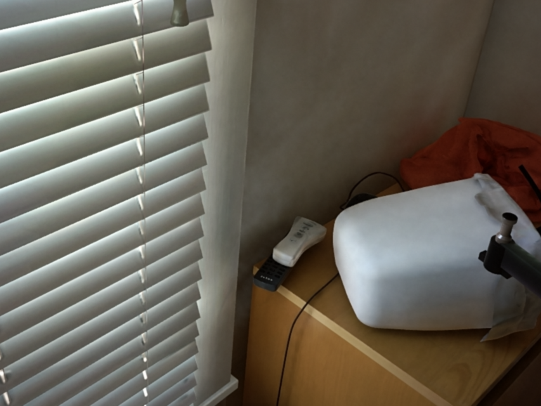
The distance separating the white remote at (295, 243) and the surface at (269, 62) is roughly 0.3 m.
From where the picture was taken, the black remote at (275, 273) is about 1.2 m away.
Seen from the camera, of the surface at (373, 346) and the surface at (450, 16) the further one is the surface at (450, 16).
